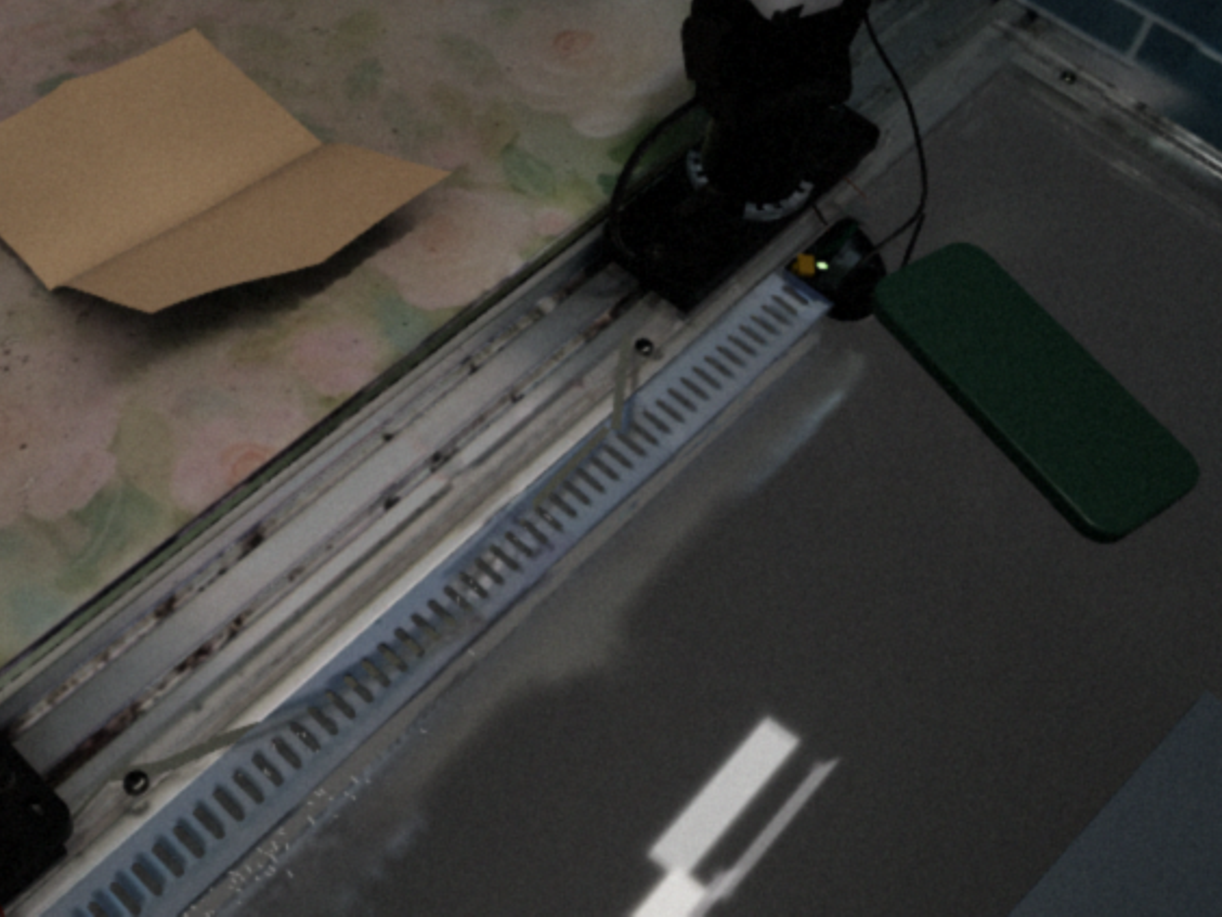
I need the length of the green rectangular slab seen at <952, 293>. Answer in centimetres. Just the number.
Answer:
20.0
